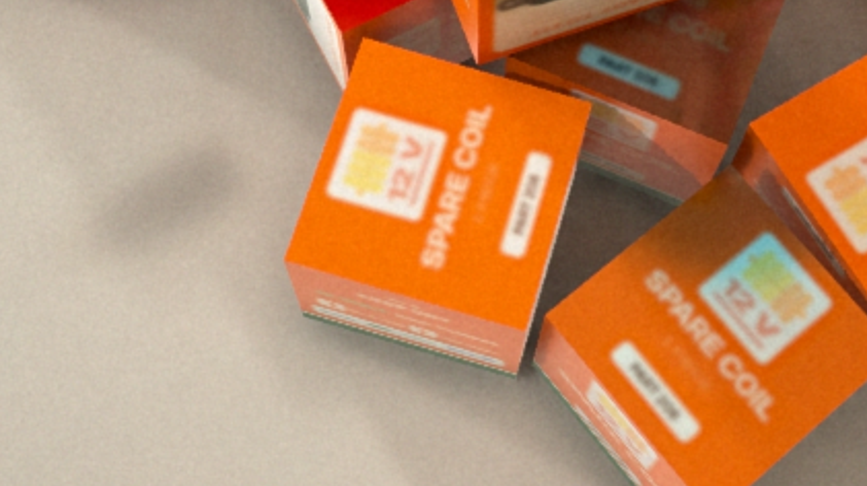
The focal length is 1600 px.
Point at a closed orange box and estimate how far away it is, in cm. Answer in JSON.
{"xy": [653, 342], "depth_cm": 30.3}
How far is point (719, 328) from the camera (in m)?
0.30
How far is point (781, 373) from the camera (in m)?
0.30
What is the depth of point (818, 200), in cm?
31.5
